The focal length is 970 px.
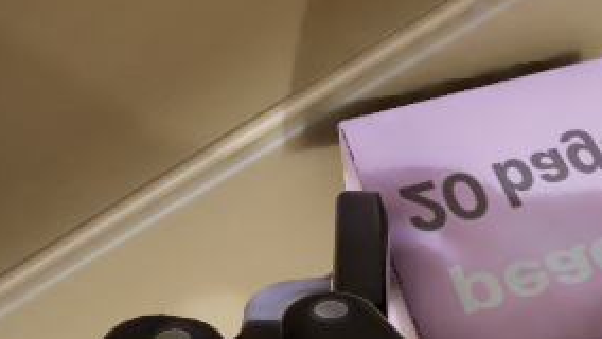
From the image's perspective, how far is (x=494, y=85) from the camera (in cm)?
17.8

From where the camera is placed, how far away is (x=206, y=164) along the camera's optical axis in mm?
191

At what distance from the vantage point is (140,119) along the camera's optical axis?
0.669 feet

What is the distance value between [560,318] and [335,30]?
0.243ft

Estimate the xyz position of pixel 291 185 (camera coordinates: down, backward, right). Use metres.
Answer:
(0.003, -0.196, -0.002)

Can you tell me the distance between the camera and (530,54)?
185mm

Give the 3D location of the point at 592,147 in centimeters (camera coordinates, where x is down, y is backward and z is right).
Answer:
(-0.4, -16.6, 5.1)

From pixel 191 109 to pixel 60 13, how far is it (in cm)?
6.4

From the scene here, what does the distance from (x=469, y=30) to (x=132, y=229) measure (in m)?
0.077

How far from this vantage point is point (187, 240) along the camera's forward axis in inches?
7.92

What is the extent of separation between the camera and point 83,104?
0.713ft

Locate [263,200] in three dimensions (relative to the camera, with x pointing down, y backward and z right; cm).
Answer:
(0.6, -19.8, -0.7)

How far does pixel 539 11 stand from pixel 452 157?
0.114ft

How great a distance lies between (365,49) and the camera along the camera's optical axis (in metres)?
0.182

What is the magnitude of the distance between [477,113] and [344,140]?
0.025m

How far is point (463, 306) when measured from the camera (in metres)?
0.148

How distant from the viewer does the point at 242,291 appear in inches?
8.50
